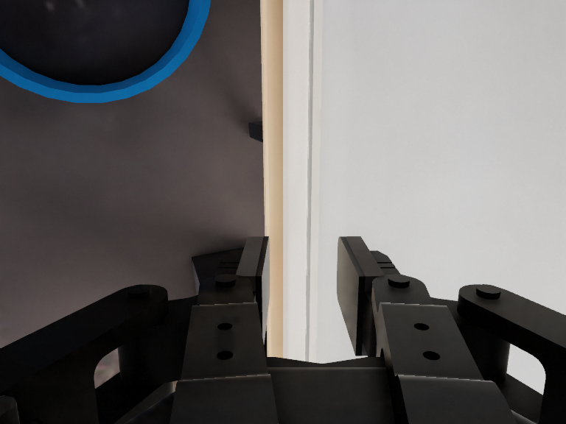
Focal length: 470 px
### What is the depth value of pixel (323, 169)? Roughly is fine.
That's 20cm.

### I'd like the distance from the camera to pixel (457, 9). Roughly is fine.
Estimated at 20cm.

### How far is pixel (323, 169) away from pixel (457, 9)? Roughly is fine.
They're about 9cm apart.

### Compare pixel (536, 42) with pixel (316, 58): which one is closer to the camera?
Pixel (316, 58), by the look of it.

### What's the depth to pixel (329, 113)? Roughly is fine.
19cm.

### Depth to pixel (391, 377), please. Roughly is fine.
Approximately 7cm.

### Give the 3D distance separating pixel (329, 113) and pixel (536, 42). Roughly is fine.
approx 10cm

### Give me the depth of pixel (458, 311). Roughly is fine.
10cm, roughly.

